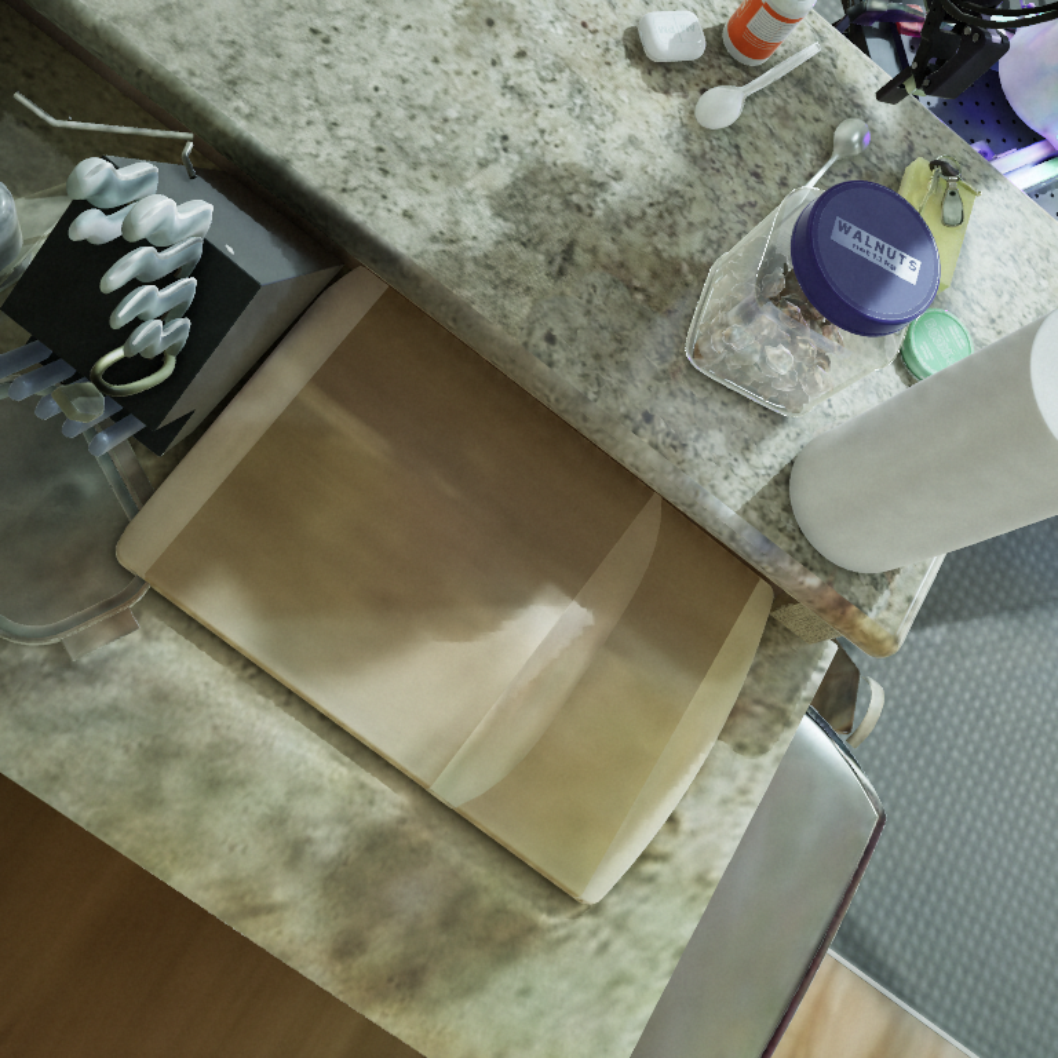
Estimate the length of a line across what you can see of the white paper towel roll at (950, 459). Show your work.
Physical span ≈ 12.4 cm
Endpoints: (911, 386), (991, 537)
Apparent span = √((991 − 911)² + (537 − 386)²) = 171 px
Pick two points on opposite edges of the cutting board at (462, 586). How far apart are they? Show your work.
Physical span ≈ 49.4 cm
Endpoints: (228, 404), (699, 769)
Apparent span = √((699 − 228)² + (769 − 404)²) = 596 px
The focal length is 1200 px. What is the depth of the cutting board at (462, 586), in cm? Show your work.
Depth = focal length × physical span / apparent span = 1200 × 49.4 / 596 = 99.5 cm
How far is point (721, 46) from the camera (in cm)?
109.2
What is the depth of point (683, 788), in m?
1.011
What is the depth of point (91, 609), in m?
0.891
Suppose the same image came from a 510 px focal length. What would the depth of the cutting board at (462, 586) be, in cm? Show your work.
Depth = focal length × physical span / apparent span = 510 × 49.4 / 596 = 42.3 cm
